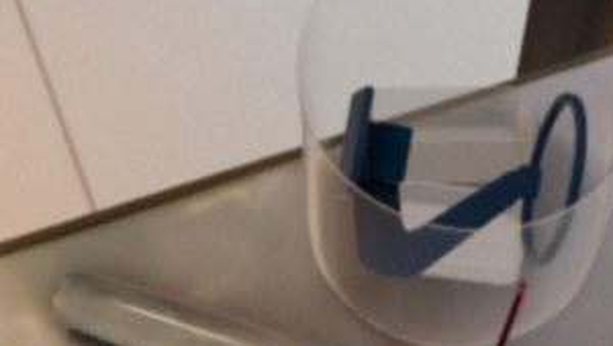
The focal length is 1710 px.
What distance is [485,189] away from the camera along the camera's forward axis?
0.62m

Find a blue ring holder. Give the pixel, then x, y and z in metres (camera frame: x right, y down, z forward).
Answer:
(493, 199), at (0.068, 0.010, 0.623)

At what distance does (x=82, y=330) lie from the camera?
0.62 metres

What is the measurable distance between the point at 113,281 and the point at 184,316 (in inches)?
1.26

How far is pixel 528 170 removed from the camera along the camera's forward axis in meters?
0.63

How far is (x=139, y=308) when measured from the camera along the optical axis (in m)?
0.61

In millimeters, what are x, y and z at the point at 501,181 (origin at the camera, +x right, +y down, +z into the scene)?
(72, 3, 624)

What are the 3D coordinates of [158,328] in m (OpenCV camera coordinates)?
(-0.052, 0.055, 0.608)

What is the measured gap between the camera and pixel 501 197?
623 mm

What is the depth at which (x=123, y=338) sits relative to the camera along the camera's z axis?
61.3cm

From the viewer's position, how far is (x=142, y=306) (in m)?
0.61

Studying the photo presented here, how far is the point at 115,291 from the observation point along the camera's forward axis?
24.27 inches
